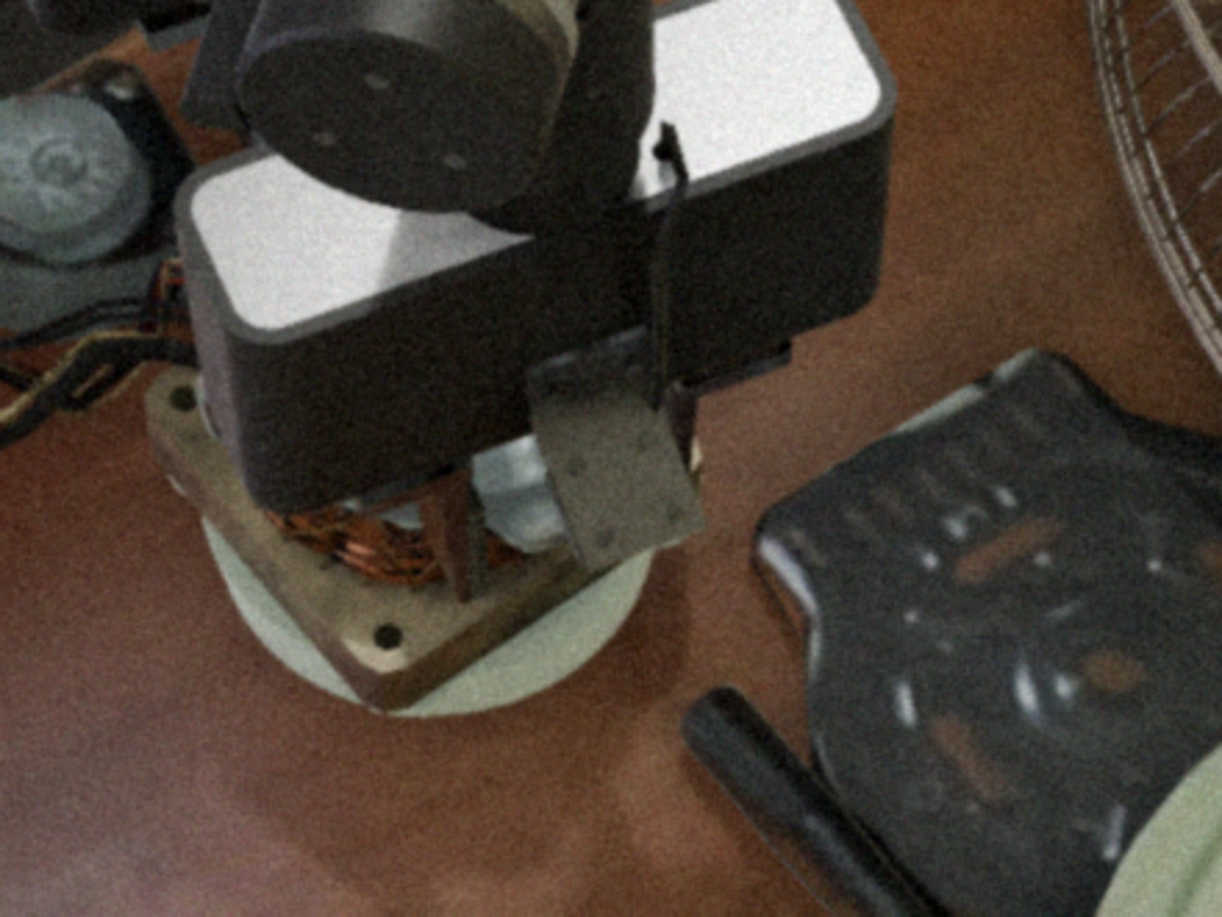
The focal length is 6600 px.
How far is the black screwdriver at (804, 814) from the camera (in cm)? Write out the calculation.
Real size ≈ 1.9 cm
Opposite edges: (769, 845), (832, 792)
Size in pixels = √((832 - 769)² + (845 - 792)²) = 82 px
Depth = focal length · real size / size in pixels = 6600 · 1.9 / 82 = 152.9 cm
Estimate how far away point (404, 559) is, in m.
1.486
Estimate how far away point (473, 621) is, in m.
1.490
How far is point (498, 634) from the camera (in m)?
1.505
